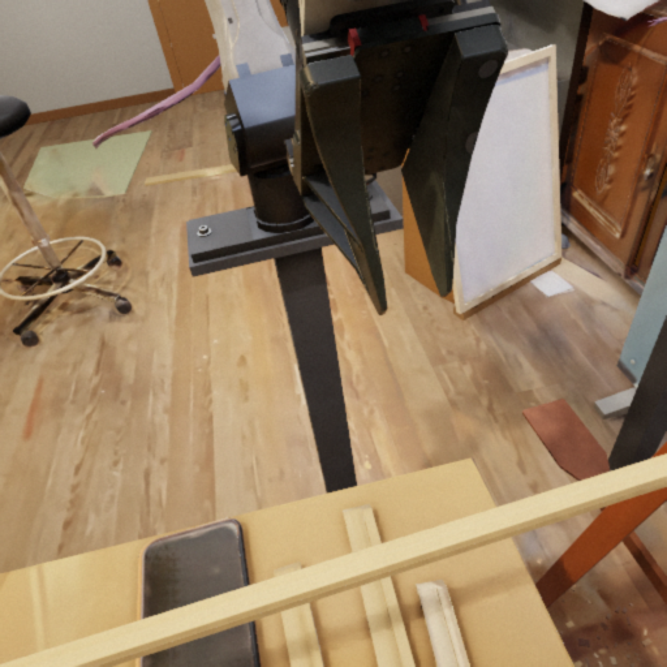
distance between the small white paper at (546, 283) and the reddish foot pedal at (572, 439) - 1.08 metres
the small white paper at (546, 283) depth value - 1.87 metres
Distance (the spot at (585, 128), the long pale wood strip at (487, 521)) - 1.89 metres
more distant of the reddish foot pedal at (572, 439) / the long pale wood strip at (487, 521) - The reddish foot pedal
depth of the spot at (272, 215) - 0.53 metres
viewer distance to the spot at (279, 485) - 1.38 metres
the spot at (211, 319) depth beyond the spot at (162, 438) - 0.39 metres
